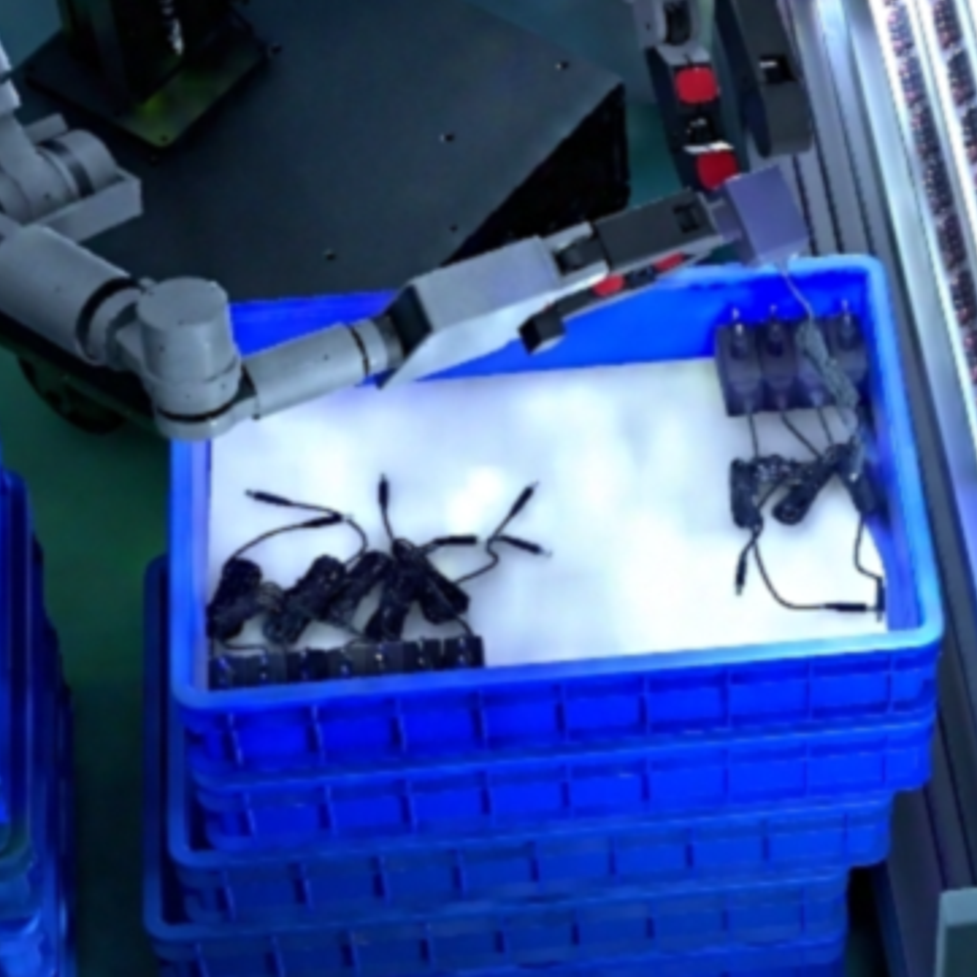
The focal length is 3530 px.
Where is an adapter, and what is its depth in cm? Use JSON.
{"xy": [764, 236], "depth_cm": 281.1}
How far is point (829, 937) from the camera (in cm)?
326.2
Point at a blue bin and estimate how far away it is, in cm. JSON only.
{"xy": [336, 705], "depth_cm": 289.9}
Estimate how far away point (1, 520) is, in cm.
324.5
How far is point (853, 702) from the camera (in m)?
2.98
